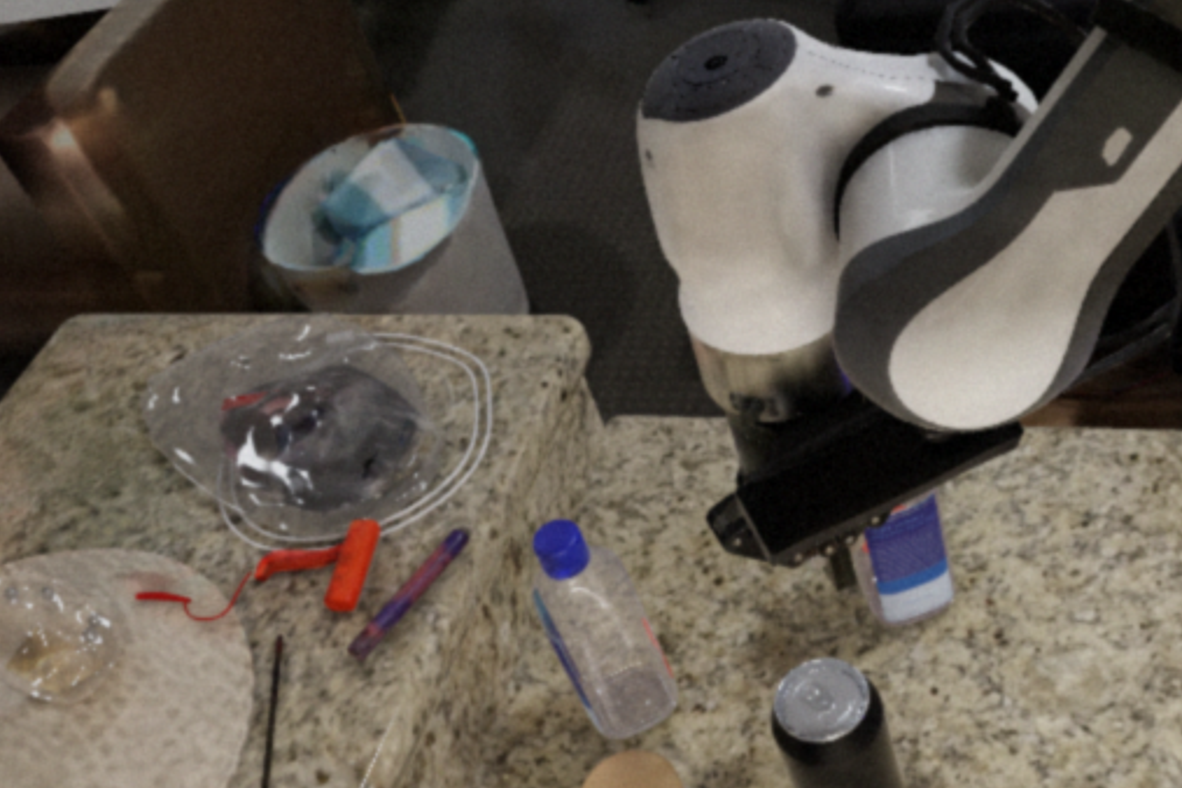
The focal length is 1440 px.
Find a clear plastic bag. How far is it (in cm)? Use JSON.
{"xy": [234, 430], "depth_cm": 105.1}
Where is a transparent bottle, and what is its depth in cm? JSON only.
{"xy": [618, 677], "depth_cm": 91.8}
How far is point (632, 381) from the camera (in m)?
2.62
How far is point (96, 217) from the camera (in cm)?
228.4
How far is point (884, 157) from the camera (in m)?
0.59
